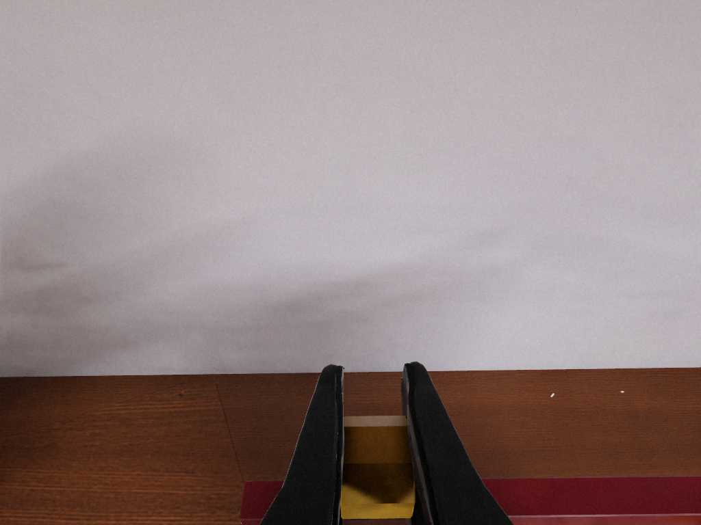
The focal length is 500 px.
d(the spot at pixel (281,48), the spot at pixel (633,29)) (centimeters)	14.2
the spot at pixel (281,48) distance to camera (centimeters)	20.4
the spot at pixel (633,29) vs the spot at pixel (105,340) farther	spot at pixel (105,340)
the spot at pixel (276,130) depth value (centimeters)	23.7
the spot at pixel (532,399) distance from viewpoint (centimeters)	43.9
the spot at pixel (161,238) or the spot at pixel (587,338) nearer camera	spot at pixel (161,238)
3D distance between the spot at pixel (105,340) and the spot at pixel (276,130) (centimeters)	26.3
